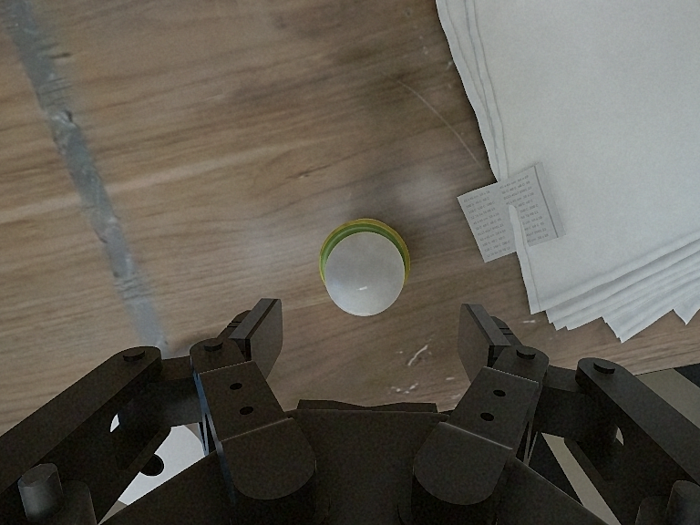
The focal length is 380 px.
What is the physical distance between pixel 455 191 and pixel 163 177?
19.3cm

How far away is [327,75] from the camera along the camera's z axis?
236 millimetres

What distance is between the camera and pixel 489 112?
0.220 metres

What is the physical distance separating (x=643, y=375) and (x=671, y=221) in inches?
50.36

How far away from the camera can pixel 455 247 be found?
25.8 cm

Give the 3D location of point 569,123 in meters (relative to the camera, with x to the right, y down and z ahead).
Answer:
(0.134, -0.085, 0.225)

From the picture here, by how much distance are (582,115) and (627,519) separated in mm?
221

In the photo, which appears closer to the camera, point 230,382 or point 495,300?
point 230,382

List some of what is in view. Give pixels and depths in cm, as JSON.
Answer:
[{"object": "white cloth", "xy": [595, 106], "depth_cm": 22.2}, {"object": "yellow egg cup", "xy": [383, 226], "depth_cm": 22.0}, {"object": "white egg", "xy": [367, 272], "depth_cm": 19.0}]

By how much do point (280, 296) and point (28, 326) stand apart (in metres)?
0.192

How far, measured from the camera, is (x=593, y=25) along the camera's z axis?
0.211 meters

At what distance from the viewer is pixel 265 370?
0.434 ft

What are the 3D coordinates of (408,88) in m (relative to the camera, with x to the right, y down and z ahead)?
(0.037, -0.107, 0.234)

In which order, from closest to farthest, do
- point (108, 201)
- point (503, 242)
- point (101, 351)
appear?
point (503, 242), point (108, 201), point (101, 351)

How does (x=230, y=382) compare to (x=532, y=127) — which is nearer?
(x=230, y=382)

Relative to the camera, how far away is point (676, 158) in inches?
8.84

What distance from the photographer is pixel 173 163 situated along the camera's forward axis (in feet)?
0.849

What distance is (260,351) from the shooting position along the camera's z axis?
0.412 ft
